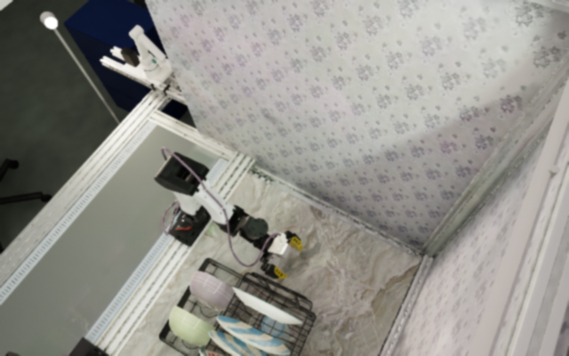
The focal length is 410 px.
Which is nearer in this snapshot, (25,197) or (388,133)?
(388,133)

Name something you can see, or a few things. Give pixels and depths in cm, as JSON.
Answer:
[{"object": "black dish rack", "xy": [311, 313], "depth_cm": 127.3}, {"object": "purple bowl", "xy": [219, 299], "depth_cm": 122.5}, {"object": "white plate", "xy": [264, 305], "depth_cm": 97.7}, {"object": "light green bowl", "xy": [195, 326], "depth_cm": 117.2}]

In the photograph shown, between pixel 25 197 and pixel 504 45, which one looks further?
pixel 25 197

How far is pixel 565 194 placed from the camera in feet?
1.336

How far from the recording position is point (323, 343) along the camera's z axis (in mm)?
1287

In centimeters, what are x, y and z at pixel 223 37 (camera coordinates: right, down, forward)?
(-16.0, -36.7, 108.6)

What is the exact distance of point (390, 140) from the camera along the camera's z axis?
105.7 cm

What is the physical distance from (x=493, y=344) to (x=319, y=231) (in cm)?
107.7

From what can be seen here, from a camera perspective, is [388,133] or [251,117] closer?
[388,133]

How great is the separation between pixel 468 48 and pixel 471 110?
0.505 ft

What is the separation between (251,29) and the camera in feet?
3.289

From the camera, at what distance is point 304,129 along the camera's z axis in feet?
4.056

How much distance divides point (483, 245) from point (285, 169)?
83.1 centimetres

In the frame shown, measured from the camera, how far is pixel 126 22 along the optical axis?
2138 millimetres

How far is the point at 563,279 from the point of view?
369 mm

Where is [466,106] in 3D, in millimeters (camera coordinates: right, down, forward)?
(368, -145, 839)

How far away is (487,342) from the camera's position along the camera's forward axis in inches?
14.91

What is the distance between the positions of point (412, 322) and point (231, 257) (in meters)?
0.619
